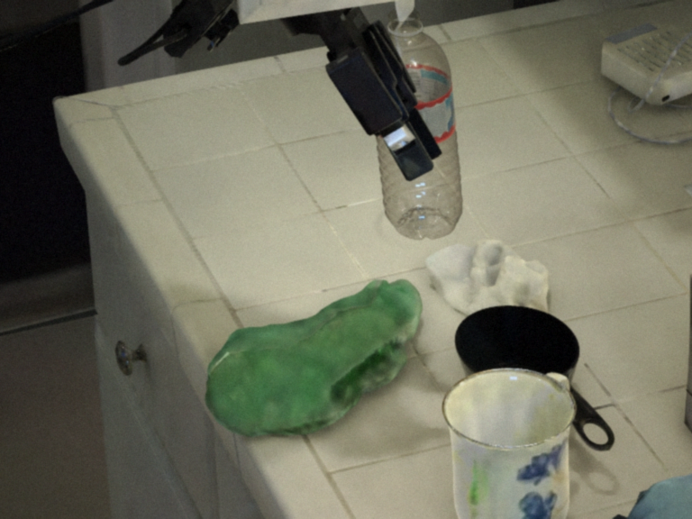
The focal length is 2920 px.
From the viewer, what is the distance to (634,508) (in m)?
1.88

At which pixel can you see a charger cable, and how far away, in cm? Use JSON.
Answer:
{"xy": [619, 123], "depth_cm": 245.1}

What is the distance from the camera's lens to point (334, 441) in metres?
2.09

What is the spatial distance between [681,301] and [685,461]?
204 mm

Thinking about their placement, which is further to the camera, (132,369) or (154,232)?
(132,369)

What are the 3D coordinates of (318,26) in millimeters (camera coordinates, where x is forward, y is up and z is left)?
(1981, 158, 19)

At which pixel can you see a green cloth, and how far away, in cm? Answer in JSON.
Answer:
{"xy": [299, 393], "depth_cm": 209.4}

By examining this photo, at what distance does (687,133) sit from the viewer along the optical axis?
2441mm

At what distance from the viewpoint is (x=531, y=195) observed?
93.06 inches

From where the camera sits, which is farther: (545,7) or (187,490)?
(545,7)

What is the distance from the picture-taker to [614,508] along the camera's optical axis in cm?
201.5

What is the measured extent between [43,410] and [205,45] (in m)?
0.51

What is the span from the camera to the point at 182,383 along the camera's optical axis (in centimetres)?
230.7

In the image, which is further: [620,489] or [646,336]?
[646,336]

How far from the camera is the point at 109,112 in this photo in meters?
2.50

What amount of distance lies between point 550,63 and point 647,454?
574 mm

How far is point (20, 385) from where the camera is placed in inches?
147.88

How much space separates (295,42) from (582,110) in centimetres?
128.8

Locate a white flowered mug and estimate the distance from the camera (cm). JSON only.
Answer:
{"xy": [493, 455], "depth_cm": 191.5}

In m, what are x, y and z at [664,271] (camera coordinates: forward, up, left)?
(2.264, -0.009, -0.247)
